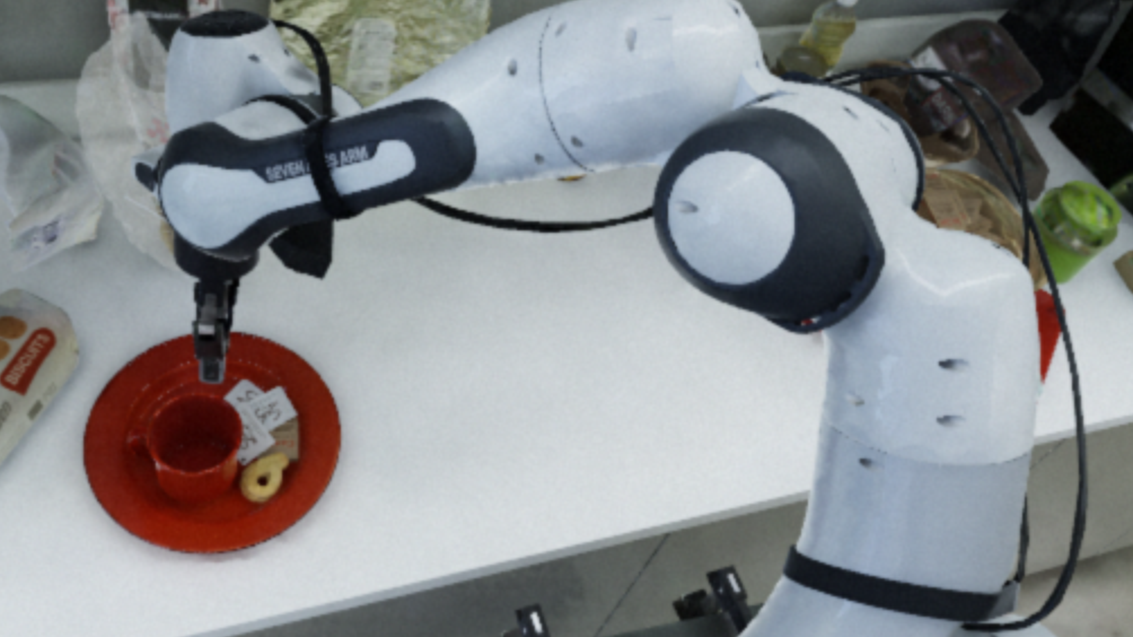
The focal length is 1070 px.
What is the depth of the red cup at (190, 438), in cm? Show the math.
Actual size ~ 10.5 cm
Edge pixels: (162, 404), (229, 485)
Size in pixels = sqrt((229 - 162)**2 + (485 - 404)**2) = 105 px
Distance from the camera = focal length * actual size / size in pixels = 1070 * 10.5 / 105 = 107.0 cm
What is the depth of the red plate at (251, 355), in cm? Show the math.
Actual size ~ 25.8 cm
Edge pixels: (84, 442), (340, 442)
Size in pixels = 340 - 84 = 256 px
Distance from the camera = focal length * actual size / size in pixels = 1070 * 25.8 / 256 = 107.8 cm
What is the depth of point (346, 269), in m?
1.30
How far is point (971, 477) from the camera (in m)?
0.55
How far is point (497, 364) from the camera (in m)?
1.25
